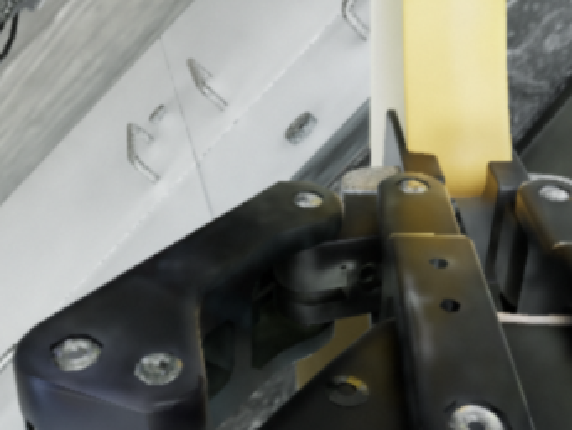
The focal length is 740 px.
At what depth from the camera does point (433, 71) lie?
146mm

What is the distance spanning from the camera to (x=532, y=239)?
0.395 ft

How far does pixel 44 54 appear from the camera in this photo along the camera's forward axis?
112.0 centimetres

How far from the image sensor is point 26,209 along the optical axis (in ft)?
3.06

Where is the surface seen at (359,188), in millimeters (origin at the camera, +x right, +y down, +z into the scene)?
(14, -5, 138)

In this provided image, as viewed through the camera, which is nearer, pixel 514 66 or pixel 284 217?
pixel 284 217

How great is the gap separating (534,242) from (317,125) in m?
0.32

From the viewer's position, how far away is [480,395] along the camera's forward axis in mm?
79

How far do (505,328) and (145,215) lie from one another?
48.3cm

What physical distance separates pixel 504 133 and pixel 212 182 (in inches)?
14.50

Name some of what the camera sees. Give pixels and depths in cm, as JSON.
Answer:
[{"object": "bread slice", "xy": [450, 32], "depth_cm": 14.5}, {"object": "cabinet door", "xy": [234, 20], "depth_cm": 76.5}]

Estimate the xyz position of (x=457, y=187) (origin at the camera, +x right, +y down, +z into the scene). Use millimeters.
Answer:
(34, -6, 145)

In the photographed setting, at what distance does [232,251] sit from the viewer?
0.11 meters

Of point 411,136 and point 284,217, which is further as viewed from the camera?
point 411,136

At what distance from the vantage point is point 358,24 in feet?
1.48

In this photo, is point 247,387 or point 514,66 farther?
point 514,66

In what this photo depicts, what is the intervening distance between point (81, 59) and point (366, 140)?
2.907ft

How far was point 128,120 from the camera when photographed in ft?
2.72
